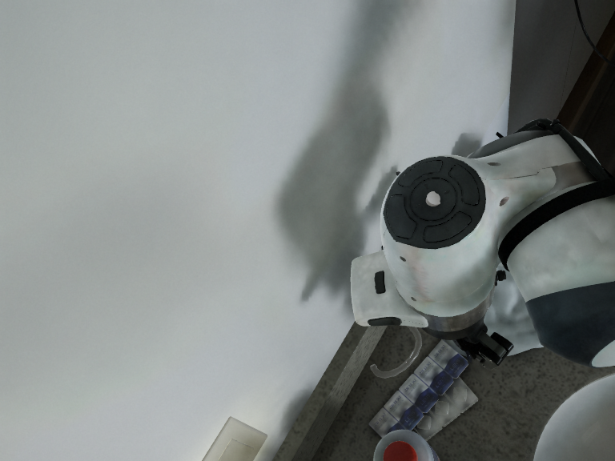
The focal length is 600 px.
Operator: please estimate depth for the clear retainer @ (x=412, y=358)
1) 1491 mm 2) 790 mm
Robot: 2
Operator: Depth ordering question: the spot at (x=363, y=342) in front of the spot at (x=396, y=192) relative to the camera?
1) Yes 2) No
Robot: 2
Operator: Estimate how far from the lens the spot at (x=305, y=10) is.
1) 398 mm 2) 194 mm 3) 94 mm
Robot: 1
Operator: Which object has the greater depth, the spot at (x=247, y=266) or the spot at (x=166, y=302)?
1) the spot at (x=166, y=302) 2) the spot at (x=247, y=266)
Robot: 2
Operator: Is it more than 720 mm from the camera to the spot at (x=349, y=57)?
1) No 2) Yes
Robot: 1
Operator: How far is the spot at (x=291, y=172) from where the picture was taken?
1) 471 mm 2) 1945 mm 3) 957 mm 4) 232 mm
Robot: 1
